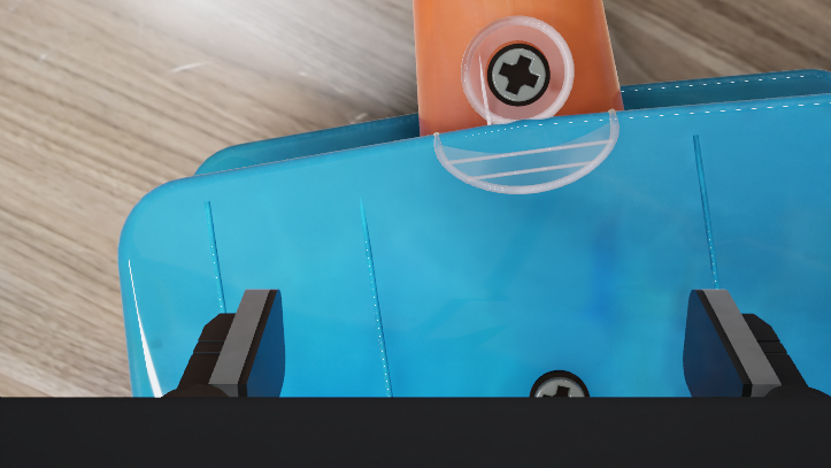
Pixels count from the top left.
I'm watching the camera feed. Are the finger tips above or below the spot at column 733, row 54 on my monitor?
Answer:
In the picture, the finger tips are below the spot at column 733, row 54.
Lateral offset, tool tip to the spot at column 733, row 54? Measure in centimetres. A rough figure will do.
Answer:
About 11 cm right, I think.
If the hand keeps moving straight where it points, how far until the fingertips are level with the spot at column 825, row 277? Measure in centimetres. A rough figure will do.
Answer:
Roughly 5 cm.
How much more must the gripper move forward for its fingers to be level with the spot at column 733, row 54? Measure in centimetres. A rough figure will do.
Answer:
20 cm forward.
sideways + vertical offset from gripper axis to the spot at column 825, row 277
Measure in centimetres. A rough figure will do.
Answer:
Move 10 cm right and 2 cm down.
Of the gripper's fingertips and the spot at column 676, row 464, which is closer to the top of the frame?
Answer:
The gripper's fingertips are nearer the top of the frame than the spot at column 676, row 464.
